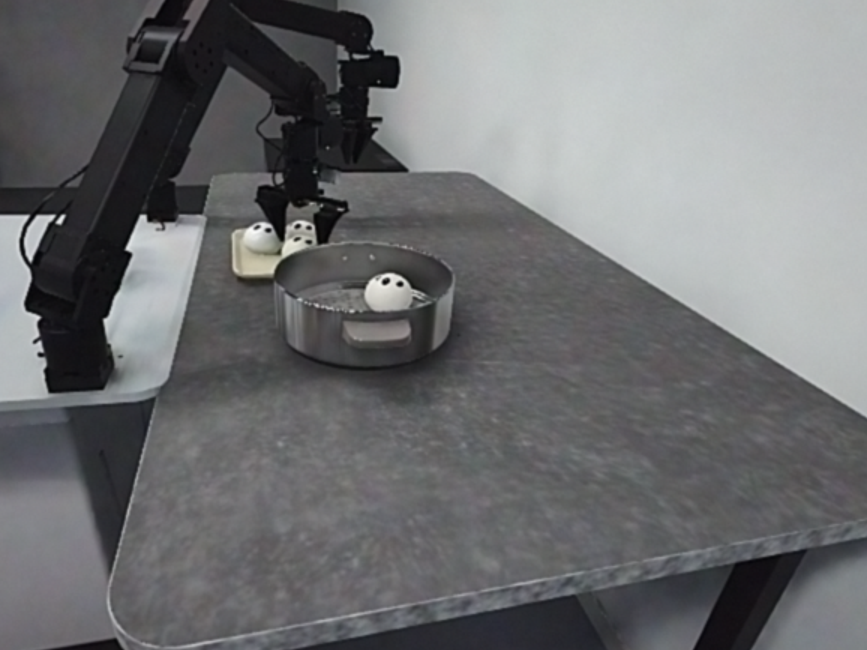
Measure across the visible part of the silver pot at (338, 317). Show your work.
Physical size ≈ 21.9 cm
Opposite edges: (276, 306), (451, 306)
Size in pixels = 451 - 276 = 175 px
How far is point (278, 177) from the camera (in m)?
1.515
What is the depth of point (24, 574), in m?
0.830
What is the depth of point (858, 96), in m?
0.595
